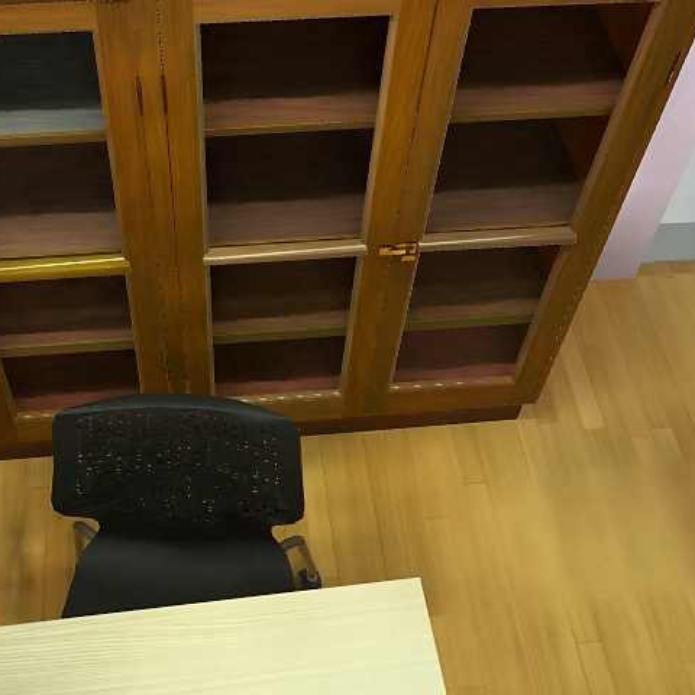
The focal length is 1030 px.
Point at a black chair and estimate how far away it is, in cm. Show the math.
Position in the image: (139, 536)
Endpoints: (56, 511), (302, 482)
Size in the image = sqrt((302 - 56)^2 + (511 - 482)^2) = 248 px
Real size: about 45.7 cm
Depth = focal length * real size / size in the image = 1030 * 45.7 / 248 = 189.8 cm
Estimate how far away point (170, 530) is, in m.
2.013
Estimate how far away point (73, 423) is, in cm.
176.2
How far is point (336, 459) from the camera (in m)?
2.646
